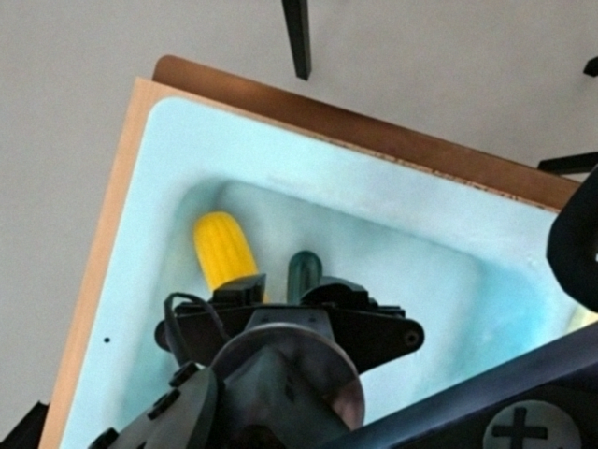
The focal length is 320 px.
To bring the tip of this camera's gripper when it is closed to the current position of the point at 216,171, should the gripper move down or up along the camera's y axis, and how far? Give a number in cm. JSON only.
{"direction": "up", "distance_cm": 7.0}

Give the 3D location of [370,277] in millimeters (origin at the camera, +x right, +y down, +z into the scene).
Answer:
(50, 37, 225)

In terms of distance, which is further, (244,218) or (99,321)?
(244,218)

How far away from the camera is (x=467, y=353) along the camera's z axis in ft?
0.70

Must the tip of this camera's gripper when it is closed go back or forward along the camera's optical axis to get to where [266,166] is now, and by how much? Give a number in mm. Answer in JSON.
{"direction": "back", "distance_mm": 19}

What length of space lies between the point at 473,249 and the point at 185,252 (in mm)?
169

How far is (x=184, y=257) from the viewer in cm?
21.1

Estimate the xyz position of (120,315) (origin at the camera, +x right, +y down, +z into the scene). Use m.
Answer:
(-0.100, 0.051, 0.181)

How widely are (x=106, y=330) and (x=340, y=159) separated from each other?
0.16 metres

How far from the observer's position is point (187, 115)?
6.65 inches

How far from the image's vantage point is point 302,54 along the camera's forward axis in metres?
0.75

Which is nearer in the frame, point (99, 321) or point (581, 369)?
point (581, 369)

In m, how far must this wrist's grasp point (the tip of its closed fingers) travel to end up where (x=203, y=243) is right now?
0.06

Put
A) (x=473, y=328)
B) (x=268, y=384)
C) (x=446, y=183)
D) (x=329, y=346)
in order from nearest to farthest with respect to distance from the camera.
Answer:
1. (x=268, y=384)
2. (x=329, y=346)
3. (x=446, y=183)
4. (x=473, y=328)

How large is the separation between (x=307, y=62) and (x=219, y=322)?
2.769 feet

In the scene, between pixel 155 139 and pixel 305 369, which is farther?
pixel 155 139

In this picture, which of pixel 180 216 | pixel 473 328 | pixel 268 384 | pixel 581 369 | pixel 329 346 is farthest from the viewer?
pixel 473 328

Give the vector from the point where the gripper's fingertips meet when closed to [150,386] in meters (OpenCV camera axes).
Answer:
(-0.098, 0.070, 0.034)

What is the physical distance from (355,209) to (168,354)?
17.5 cm

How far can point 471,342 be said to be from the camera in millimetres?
212

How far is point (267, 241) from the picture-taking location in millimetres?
227

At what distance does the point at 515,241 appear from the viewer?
16.4cm

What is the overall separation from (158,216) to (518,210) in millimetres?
186

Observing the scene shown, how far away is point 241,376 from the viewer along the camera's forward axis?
67 mm

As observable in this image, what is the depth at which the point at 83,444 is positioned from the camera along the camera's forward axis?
0.19 meters

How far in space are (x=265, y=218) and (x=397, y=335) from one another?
128mm

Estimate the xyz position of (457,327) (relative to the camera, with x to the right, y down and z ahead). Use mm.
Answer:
(109, 71, 223)
